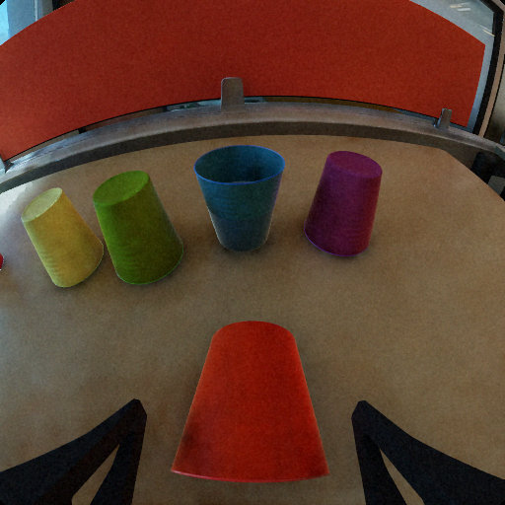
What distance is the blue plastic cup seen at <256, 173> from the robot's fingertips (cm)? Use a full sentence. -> The gap between the jaw tips and the blue plastic cup seen at <256, 173> is about 20.8 cm.
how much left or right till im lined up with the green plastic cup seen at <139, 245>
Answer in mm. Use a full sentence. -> Compared with the fingertips, the green plastic cup seen at <139, 245> sits off to the side by 90 mm left.
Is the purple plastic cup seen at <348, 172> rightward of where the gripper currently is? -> Yep.
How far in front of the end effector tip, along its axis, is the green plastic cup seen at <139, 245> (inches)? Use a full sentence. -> The remaining forward travel before the fingers are even with the green plastic cup seen at <139, 245> is 4.5 in.
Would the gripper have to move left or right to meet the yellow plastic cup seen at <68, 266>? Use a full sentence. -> Compared with the jaws, the yellow plastic cup seen at <68, 266> is off to the left.
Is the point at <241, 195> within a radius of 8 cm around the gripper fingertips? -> Nope.
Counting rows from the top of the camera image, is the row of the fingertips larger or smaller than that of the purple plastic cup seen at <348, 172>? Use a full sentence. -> The row number is larger for the fingertips.
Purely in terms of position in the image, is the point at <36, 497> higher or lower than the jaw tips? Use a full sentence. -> The point at <36, 497> is lower in the image.
